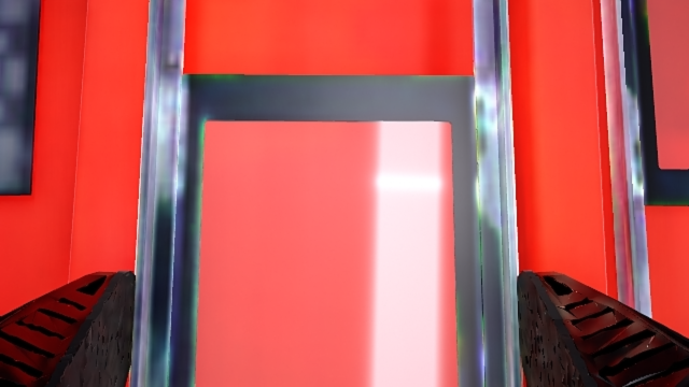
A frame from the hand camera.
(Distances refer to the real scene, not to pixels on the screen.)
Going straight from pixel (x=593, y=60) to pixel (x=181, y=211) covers 83 mm.
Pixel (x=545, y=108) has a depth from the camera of 145 mm.
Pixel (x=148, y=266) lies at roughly 113 mm from the camera.
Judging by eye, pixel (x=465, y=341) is 114 mm from the camera.
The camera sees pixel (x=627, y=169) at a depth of 152 mm.
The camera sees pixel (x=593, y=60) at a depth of 148 mm.
